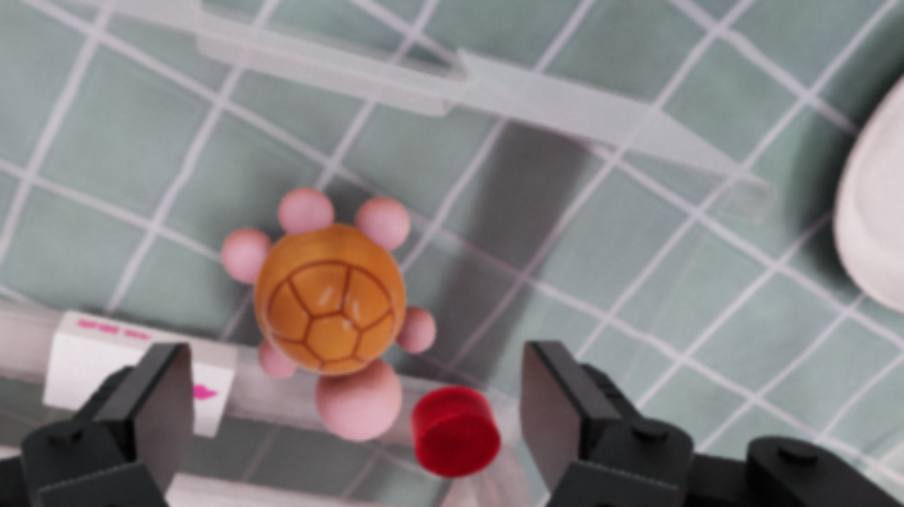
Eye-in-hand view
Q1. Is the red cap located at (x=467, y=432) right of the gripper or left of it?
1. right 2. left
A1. 1

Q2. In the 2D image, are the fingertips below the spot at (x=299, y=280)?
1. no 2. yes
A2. 2

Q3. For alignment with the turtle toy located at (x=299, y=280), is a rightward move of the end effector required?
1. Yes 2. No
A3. 2

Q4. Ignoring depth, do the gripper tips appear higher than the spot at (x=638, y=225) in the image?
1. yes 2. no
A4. 2

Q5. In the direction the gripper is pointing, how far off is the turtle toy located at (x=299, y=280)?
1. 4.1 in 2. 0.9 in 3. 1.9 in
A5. 3

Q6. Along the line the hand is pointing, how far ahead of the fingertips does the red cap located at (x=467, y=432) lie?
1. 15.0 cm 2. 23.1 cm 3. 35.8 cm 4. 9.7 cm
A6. 4

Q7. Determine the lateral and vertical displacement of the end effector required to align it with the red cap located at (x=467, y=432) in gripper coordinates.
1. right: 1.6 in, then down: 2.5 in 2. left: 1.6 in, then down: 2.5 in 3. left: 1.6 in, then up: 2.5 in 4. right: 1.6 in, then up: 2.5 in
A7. 1

